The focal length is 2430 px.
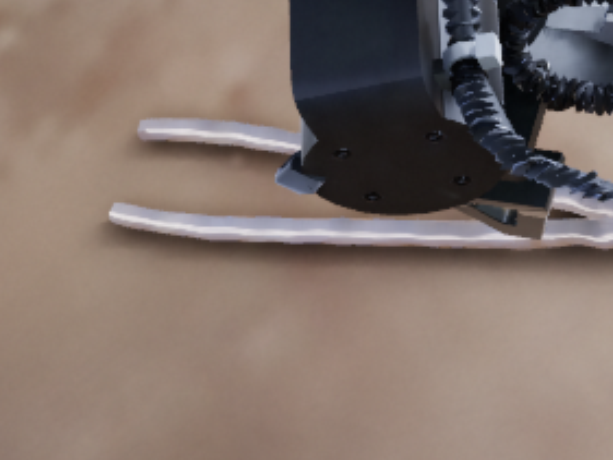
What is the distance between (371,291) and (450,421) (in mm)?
65

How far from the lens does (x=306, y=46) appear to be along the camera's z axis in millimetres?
643

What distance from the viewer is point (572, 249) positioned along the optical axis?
35.66 inches

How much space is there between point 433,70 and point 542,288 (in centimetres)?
27.4

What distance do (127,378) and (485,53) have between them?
1.159 ft

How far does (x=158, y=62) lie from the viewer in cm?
101.0

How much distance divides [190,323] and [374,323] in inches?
2.98

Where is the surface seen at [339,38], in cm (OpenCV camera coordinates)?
(0.9, -5.0, 64.1)

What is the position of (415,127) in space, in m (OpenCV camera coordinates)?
(0.029, -0.027, 0.648)

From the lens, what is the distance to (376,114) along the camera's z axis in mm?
642

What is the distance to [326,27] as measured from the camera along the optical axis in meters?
0.643

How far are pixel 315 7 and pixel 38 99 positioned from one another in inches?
15.43

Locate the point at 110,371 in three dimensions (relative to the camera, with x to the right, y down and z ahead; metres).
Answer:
(-0.076, 0.055, 0.951)

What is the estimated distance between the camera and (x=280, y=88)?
3.225 feet

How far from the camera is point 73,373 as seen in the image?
0.956 metres

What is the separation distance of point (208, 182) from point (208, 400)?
95mm

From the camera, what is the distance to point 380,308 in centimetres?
92.2

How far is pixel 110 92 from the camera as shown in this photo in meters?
1.011
